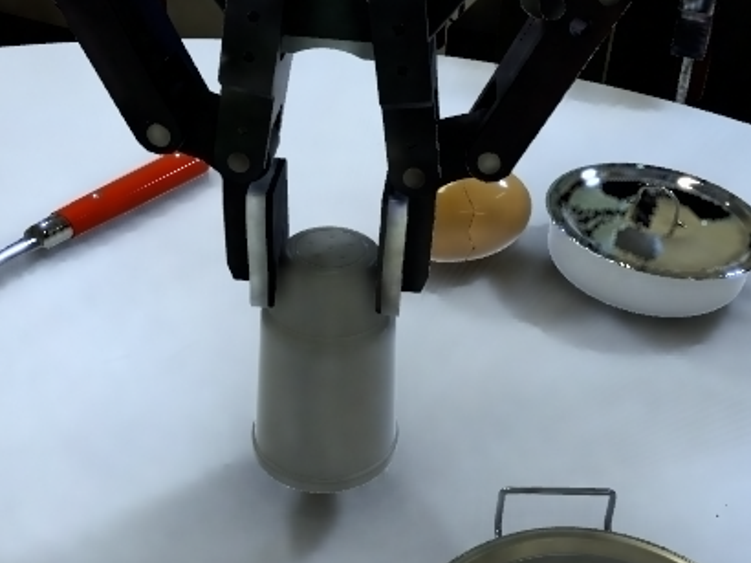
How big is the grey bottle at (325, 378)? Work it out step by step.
Real span ≈ 7.7 cm
Opposite edges: (325, 225), (325, 492)
Span in the image = 492 - 225 = 267 px
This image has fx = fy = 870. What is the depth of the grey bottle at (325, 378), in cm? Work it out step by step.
Depth = focal length · real span / span in the image = 870 · 7.7 / 267 = 25.1 cm
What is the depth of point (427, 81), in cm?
19.3
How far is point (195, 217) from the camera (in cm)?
40.5
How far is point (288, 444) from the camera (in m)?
0.247
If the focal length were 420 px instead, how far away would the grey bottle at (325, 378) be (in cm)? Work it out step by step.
Depth = focal length · real span / span in the image = 420 · 7.7 / 267 = 12.1 cm
